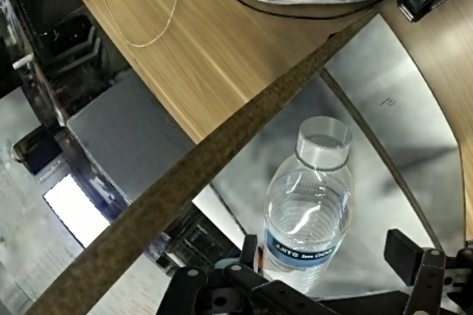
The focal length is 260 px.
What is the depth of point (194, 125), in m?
0.810
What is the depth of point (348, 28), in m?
0.223
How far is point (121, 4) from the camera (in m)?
0.659
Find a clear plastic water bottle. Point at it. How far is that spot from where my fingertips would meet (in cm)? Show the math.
Where the fingertips would meet: pixel (321, 238), depth ~ 15.9 cm
Clear plastic water bottle: pixel (294, 248), depth ~ 16.3 cm
Forward = object depth - fingertip depth = 16.3 - 15.9 = 0.4 cm
Right of the fingertips ~ -1.7 cm
Down from the fingertips ~ 0.8 cm
Straight-line distance = sqrt(forward**2 + right**2 + down**2) = sqrt(0.4**2 + (-1.7)**2 + 0.8**2) = 1.9 cm
